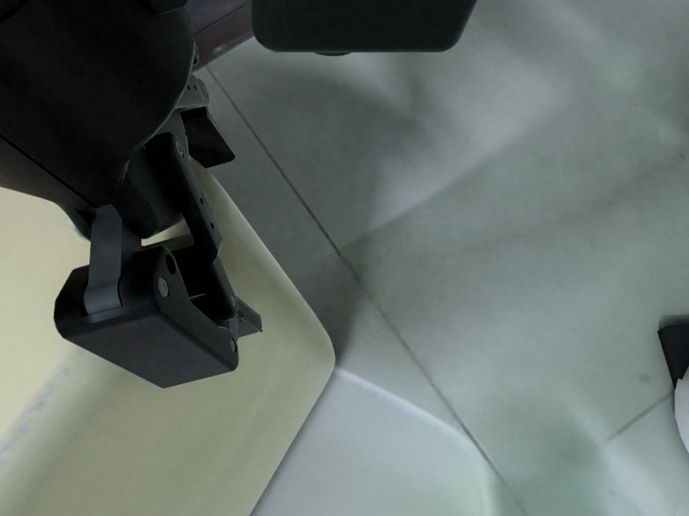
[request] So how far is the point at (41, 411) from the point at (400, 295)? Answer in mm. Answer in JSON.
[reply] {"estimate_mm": 387}
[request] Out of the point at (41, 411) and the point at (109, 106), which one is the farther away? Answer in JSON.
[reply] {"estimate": "point at (41, 411)"}
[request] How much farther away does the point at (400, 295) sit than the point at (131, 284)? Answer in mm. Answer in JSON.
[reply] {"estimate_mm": 399}
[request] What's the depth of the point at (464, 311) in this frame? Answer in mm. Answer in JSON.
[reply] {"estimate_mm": 518}
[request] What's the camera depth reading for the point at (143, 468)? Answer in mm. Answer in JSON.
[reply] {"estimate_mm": 248}
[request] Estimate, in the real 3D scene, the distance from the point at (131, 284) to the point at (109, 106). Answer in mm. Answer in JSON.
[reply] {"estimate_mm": 43}
